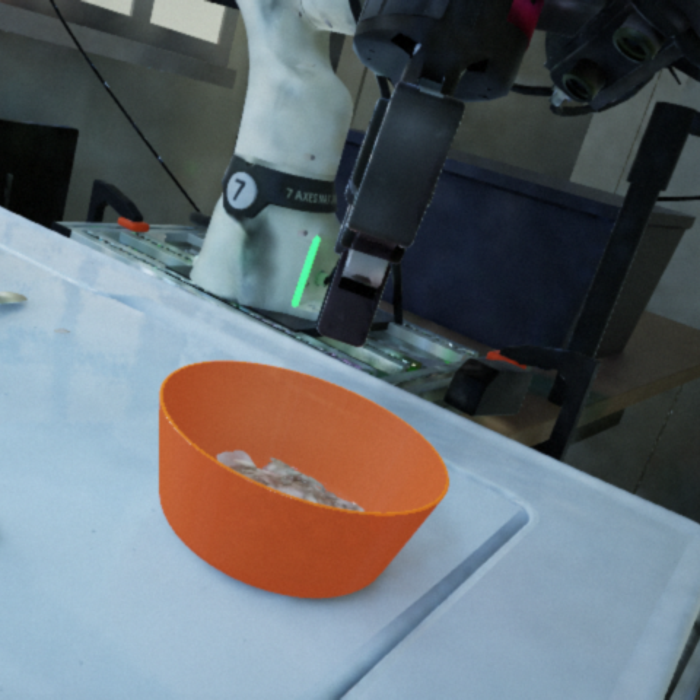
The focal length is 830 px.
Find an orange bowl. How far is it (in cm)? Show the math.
Pixel: (337, 540)
Edges: (159, 440), (419, 526)
Size in pixels = √((419 − 159)² + (526 − 440)²) = 274 px
Real size ≈ 9.9 cm
Depth = focal length × real size ÷ size in pixels = 830 × 9.9 ÷ 274 = 30.0 cm
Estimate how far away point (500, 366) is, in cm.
75.0
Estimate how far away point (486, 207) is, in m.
1.060
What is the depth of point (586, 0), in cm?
34.6
